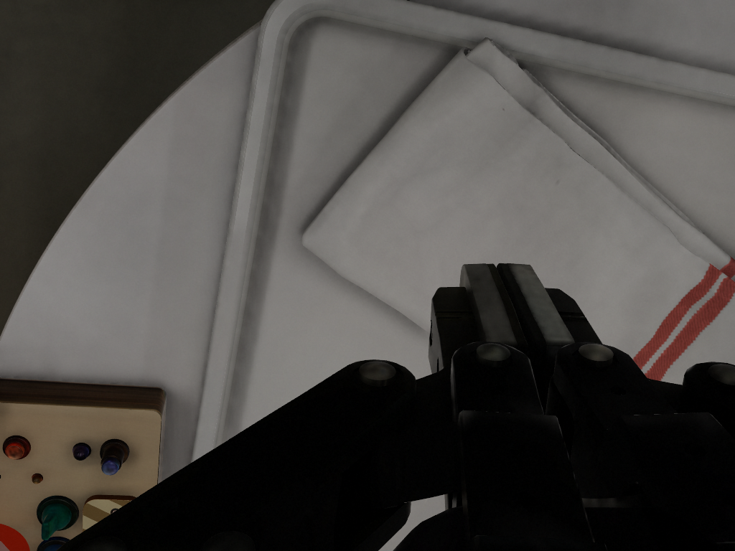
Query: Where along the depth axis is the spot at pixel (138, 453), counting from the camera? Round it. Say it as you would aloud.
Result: forty-five centimetres
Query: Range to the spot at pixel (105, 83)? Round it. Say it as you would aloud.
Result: one hundred eleven centimetres
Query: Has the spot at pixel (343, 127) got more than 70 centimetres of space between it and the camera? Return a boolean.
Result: false
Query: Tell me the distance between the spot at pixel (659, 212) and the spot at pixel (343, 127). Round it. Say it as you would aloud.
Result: nineteen centimetres
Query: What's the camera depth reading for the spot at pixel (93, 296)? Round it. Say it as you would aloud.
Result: forty-five centimetres
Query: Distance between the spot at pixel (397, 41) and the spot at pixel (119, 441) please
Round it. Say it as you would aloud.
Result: twenty-seven centimetres
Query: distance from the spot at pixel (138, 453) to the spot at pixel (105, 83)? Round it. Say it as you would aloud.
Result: seventy-eight centimetres
